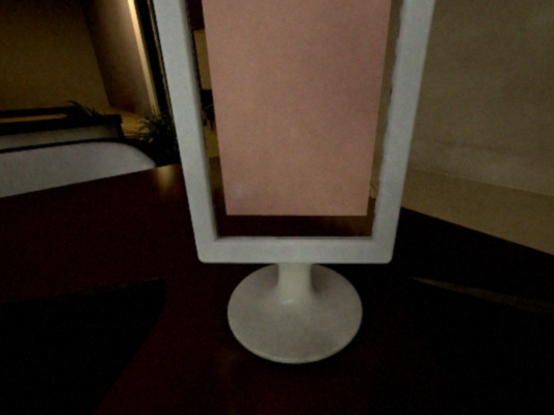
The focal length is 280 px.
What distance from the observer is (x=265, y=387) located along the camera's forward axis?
0.455 ft

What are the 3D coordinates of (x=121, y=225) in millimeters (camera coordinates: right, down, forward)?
(-161, 19, 304)

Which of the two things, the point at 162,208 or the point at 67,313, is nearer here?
the point at 67,313

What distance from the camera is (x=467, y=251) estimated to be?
0.236 meters

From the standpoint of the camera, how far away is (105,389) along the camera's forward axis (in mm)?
75

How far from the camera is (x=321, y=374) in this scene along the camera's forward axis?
14.3cm

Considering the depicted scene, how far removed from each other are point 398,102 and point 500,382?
0.370 ft

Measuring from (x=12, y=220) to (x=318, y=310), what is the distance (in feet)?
1.141

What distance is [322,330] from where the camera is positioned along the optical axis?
161mm

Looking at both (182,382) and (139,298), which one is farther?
(182,382)

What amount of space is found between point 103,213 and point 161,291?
282 millimetres

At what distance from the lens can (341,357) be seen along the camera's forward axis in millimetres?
151

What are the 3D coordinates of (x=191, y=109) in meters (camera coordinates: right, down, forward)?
(-0.040, -0.047, 0.137)

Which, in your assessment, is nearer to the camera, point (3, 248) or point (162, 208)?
point (3, 248)

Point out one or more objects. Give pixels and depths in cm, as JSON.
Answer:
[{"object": "white sign holder", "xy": [323, 85], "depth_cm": 13.1}]

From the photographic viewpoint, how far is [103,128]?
143.1 cm

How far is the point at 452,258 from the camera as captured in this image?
8.94 inches

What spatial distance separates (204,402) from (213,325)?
46mm
